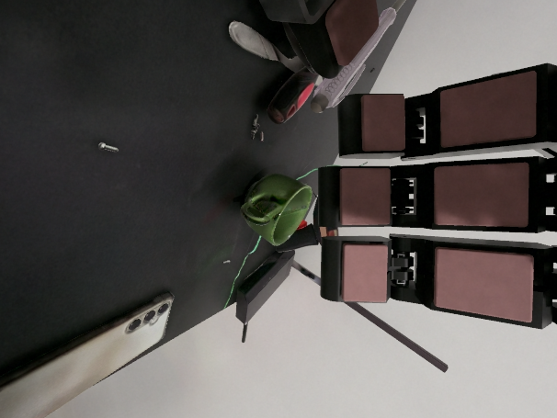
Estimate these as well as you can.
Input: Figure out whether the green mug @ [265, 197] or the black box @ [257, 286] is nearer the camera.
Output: green mug
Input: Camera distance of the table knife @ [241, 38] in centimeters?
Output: 22
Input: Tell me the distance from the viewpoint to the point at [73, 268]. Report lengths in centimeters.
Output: 21
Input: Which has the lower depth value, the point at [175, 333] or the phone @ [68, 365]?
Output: phone @ [68, 365]
